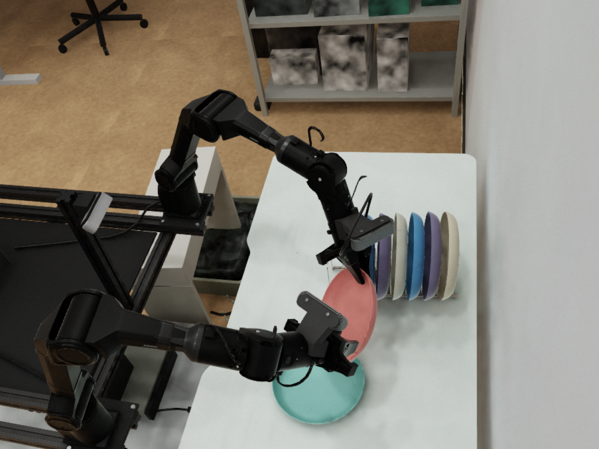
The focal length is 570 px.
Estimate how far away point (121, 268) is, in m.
1.419
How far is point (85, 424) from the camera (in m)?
1.028
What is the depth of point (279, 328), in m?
1.342
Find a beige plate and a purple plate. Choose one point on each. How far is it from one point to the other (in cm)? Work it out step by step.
Beige plate: at (399, 249), depth ~ 119.0 cm
Purple plate: at (385, 279), depth ~ 121.5 cm
Difference across the image ~ 6.9 cm
Depth difference = 121.5 - 119.0 = 2.5 cm
Total distance = sqrt(difference across the image**2 + depth difference**2) = sqrt(6.9**2 + 2.5**2) = 7.3 cm
